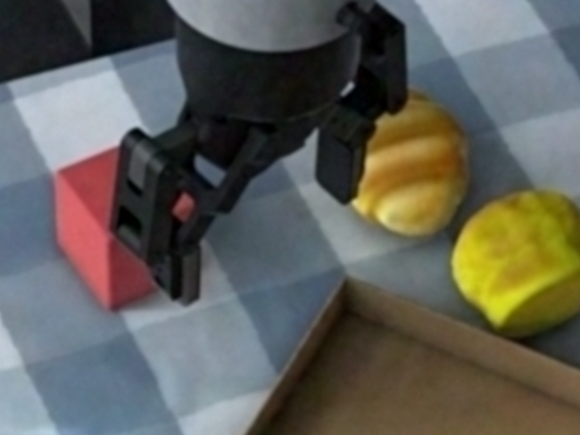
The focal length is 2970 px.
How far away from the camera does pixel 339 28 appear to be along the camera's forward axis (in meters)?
1.152

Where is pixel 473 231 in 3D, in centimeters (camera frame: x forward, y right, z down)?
(134.4, 8.3, 0.6)

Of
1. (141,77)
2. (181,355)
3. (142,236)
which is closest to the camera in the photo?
(142,236)

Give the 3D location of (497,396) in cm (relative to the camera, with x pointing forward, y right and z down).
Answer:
(133.8, 9.3, 8.1)

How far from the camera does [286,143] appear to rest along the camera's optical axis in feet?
4.080

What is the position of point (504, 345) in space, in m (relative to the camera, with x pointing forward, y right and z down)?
(1.333, 0.096, 0.057)

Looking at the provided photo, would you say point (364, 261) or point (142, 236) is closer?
point (142, 236)

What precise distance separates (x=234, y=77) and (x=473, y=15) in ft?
1.171

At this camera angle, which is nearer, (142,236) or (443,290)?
(142,236)

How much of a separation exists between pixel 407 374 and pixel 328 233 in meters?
0.094

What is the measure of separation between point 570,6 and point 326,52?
0.371 metres

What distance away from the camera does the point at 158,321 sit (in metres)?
1.366

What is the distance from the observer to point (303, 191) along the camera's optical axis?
4.669 feet

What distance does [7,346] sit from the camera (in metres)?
1.353

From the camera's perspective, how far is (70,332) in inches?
53.53

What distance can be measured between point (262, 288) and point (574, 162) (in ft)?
0.566

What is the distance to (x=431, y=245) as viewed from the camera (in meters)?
1.402

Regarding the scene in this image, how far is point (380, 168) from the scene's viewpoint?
1.385 metres

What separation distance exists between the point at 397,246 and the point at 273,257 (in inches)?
2.33

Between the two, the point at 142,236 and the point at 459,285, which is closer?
the point at 142,236

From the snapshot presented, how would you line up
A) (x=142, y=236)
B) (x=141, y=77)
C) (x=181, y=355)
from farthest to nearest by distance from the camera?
(x=141, y=77), (x=181, y=355), (x=142, y=236)

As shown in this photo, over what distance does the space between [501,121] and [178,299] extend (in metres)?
0.256

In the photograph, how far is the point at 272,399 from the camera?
1.310 metres
